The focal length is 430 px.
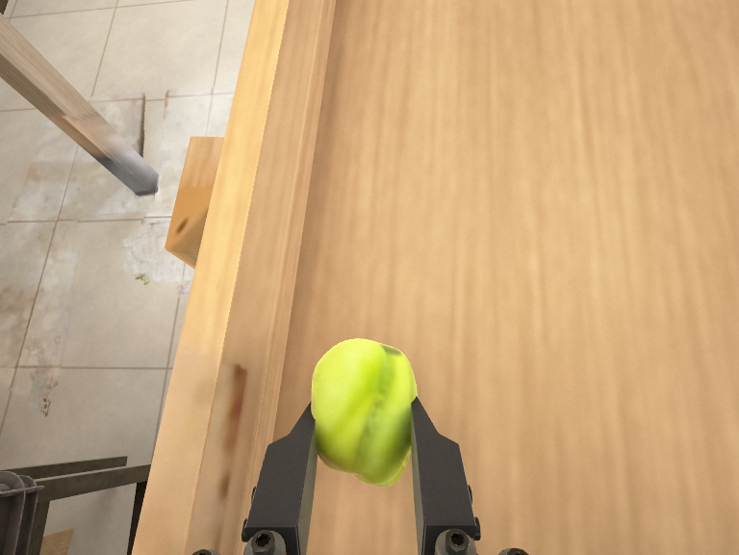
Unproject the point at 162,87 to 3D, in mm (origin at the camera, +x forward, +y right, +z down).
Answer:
(1453, -696, -638)

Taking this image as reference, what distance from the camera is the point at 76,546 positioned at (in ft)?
3.37

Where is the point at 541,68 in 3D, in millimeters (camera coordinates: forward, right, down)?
(268, 106, -129)

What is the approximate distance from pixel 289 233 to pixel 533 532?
0.571ft

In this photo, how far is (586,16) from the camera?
276 mm

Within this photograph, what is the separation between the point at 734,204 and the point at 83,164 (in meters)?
1.64

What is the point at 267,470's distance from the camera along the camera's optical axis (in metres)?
0.12

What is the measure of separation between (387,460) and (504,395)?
0.301 feet

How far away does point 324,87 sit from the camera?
28.3 cm

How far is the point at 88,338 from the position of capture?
1193 millimetres

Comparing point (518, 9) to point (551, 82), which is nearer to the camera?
point (551, 82)

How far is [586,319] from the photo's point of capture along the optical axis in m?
0.22

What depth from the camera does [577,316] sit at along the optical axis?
0.716 ft

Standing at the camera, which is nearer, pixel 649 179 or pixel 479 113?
pixel 649 179

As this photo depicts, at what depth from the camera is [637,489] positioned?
0.629ft

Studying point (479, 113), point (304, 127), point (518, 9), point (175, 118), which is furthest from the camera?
point (175, 118)

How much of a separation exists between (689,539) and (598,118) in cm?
21.5
